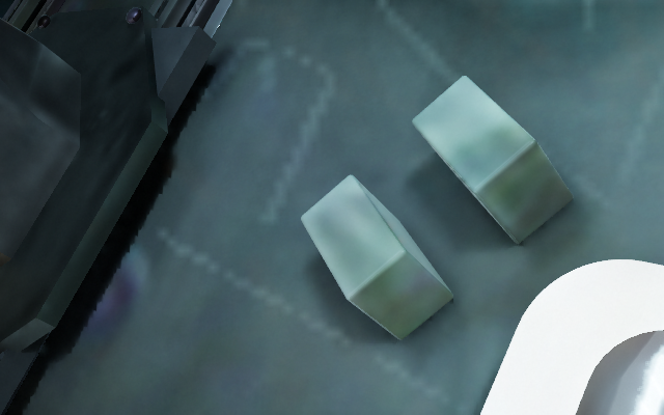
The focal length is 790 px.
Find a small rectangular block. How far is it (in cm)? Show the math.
Position in the image: (342, 238)
Opposite edges: (322, 198), (424, 322)
Span in pixels = sqrt((424 - 322)^2 + (322 - 198)^2) = 161 px
Actual span: about 4.6 cm
Depth = focal length * actual span / span in pixels = 790 * 4.6 / 161 = 22.6 cm
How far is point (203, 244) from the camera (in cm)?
29.7
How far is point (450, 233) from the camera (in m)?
0.23
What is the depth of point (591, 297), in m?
0.16
